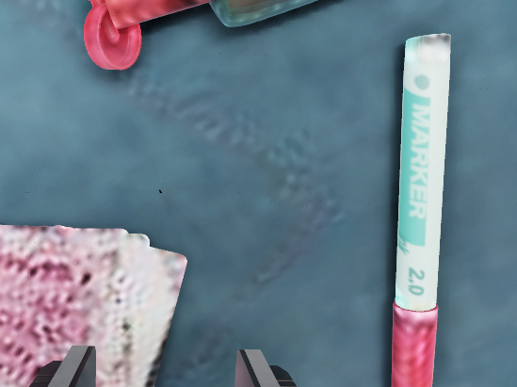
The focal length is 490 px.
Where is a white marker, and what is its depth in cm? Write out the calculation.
Location: (423, 207)
Edge pixels: (412, 310), (428, 34)
Apparent span = √((428 - 412)² + (310 - 34)²) = 276 px
Real span ≈ 10.2 cm
Distance = focal length · real span / apparent span = 490 · 10.2 / 276 = 18.1 cm
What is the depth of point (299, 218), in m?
0.201
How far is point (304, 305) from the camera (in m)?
0.211
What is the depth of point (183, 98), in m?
0.188
